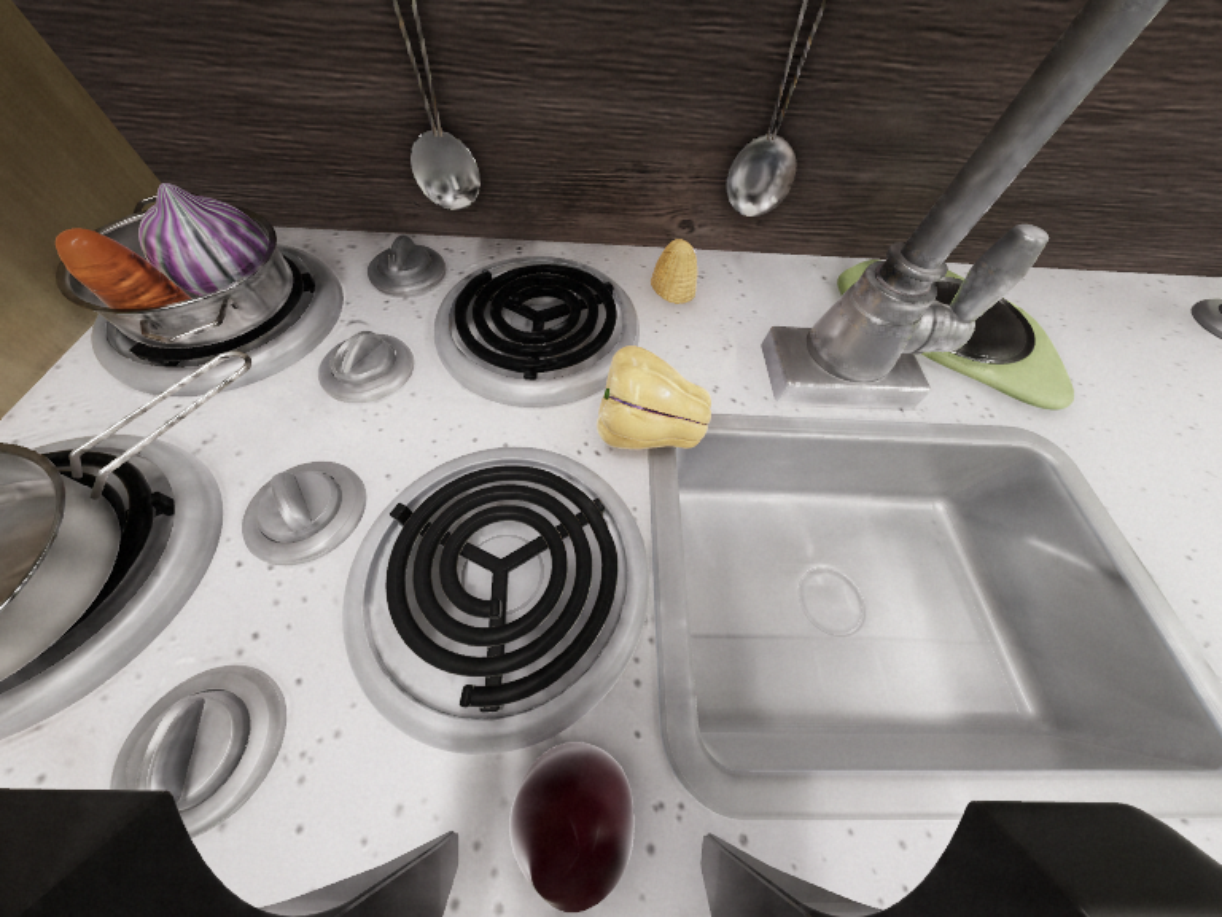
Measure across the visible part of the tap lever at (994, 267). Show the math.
Real span ≈ 2.3 cm
Opposite edges: (981, 254), (1014, 287)
Span in pixels = sqrt((1014 - 981)^2 + (287 - 254)^2) = 47 px
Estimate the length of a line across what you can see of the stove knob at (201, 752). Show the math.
Real span ≈ 3.5 cm
Opposite edges: (148, 726), (235, 769)
Span in pixels = sqrt((235 - 148)^2 + (769 - 726)^2) = 97 px
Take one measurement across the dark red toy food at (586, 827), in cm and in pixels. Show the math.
Real span ≈ 3.9 cm
Opposite edges: (509, 827), (634, 827)
Span in pixels = 634 - 509 = 125 px
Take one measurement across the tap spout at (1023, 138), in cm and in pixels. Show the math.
Real span ≈ 1.9 cm
Opposite edges: (999, 119), (1038, 151)
Span in pixels = sqrt((1038 - 999)^2 + (151 - 119)^2) = 50 px
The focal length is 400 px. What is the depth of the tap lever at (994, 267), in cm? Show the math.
Distance = focal length * real span / span in pixels = 400 * 2.3 / 47 = 19.6 cm
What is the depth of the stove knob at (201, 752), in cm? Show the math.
Distance = focal length * real span / span in pixels = 400 * 3.5 / 97 = 14.4 cm
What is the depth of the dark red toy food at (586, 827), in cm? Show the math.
Distance = focal length * real span / span in pixels = 400 * 3.9 / 125 = 12.5 cm
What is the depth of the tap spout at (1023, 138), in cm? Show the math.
Distance = focal length * real span / span in pixels = 400 * 1.9 / 50 = 15.2 cm
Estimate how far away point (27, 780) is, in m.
0.143
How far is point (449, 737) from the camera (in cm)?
14.8
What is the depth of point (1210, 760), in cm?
17.0
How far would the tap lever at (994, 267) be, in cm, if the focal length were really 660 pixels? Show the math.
Distance = focal length * real span / span in pixels = 660 * 2.3 / 47 = 32.3 cm
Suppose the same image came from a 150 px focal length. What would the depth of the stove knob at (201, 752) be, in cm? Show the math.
Distance = focal length * real span / span in pixels = 150 * 3.5 / 97 = 5.4 cm
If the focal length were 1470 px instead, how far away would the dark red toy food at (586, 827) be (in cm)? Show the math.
Distance = focal length * real span / span in pixels = 1470 * 3.9 / 125 = 45.9 cm
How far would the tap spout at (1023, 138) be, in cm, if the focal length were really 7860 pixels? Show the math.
Distance = focal length * real span / span in pixels = 7860 * 1.9 / 50 = 298.7 cm
